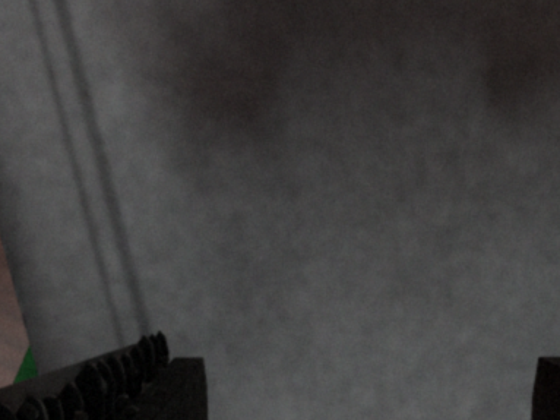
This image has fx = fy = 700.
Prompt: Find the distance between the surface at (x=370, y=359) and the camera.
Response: 121 mm

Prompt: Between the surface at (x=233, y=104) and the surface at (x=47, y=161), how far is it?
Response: 31 mm

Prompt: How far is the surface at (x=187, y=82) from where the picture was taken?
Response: 117 mm

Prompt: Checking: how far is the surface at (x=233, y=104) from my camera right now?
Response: 118 mm

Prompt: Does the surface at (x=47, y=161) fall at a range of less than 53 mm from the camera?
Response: no

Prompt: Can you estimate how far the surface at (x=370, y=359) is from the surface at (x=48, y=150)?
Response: 64 mm

